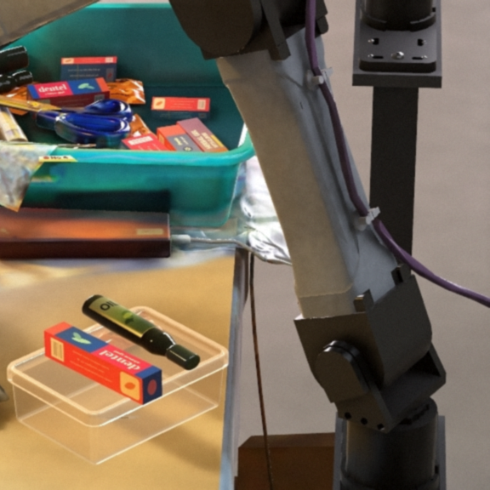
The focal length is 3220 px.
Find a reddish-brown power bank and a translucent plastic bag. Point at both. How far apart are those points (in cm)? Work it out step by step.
Reddish-brown power bank: at (47, 240), depth ~ 262.2 cm
Translucent plastic bag: at (12, 164), depth ~ 263.1 cm
Gap in the image plane ~ 6.8 cm
Depth gap = 263.1 - 262.2 = 0.9 cm
Distance = sqrt(gap in the image plane**2 + depth gap**2) = sqrt(6.8**2 + 0.9**2) = 6.9 cm
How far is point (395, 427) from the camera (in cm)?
222.0
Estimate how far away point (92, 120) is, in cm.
279.2
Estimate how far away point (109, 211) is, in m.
2.666
